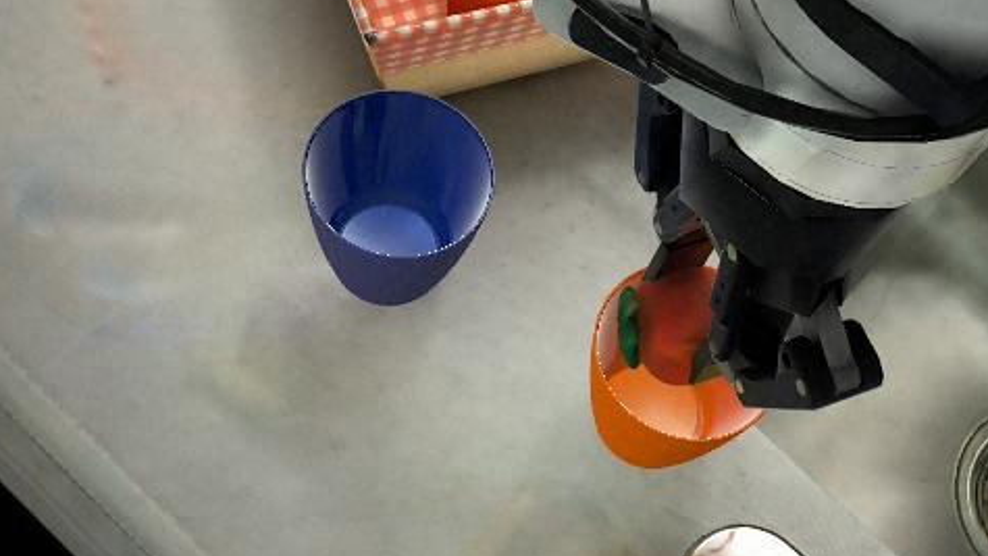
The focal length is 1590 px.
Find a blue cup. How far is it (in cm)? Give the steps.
Pixel: (387, 169)
Endpoints: (325, 255), (464, 116)
Size in pixels = √((464 - 325)² + (255 - 116)²) = 197 px
True size ≈ 8.0 cm
Depth = focal length × true size / size in pixels = 1590 × 8.0 / 197 = 64.6 cm
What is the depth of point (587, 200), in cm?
73.5
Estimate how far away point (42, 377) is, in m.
0.650
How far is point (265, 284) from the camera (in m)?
0.686
